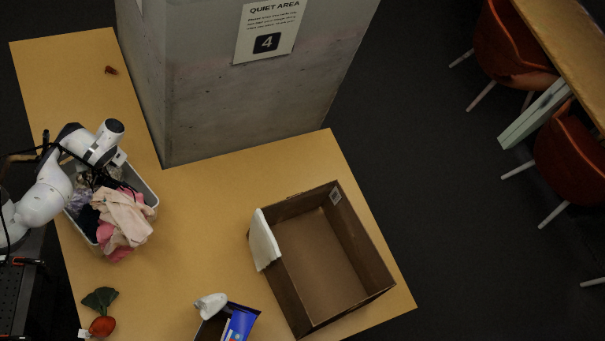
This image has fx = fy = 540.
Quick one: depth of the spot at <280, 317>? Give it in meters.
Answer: 2.11 metres
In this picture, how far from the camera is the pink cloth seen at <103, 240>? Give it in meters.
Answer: 1.89 metres
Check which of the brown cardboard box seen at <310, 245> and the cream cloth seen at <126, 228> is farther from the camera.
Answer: The brown cardboard box
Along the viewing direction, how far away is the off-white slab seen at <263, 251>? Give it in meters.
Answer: 2.04 metres
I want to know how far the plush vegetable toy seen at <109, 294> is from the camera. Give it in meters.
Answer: 1.98 metres
